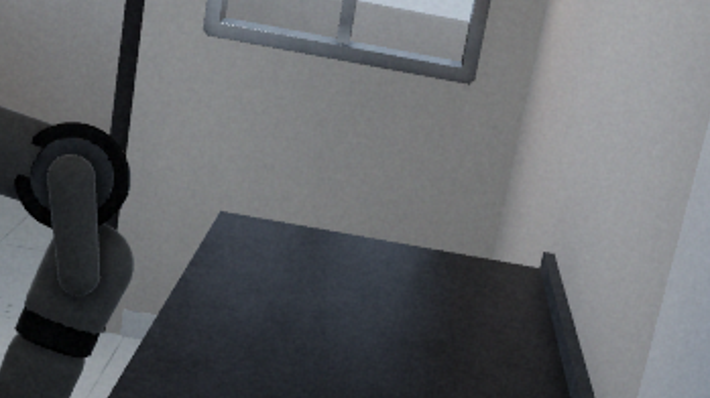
- Is it the surface at (393, 244) or the surface at (576, 352) that's farther from the camera?
- The surface at (393, 244).
- Is it the surface at (607, 327) or the surface at (253, 293) that's farther from the camera?
- The surface at (253, 293).
- Is it the surface at (654, 332) or the surface at (647, 72) that's farther from the camera?
- The surface at (647, 72).
- What depth does the camera see the surface at (407, 287) at?
- 7.4 feet.
- Now find how far the surface at (647, 72) is from the surface at (654, 332).
- 1.7 feet.
- I want to know how far the surface at (393, 244) is from the surface at (407, 287).
- 0.8 feet.
- How much is the distance from the surface at (253, 293) to the surface at (607, 327)?
- 2.1 feet.
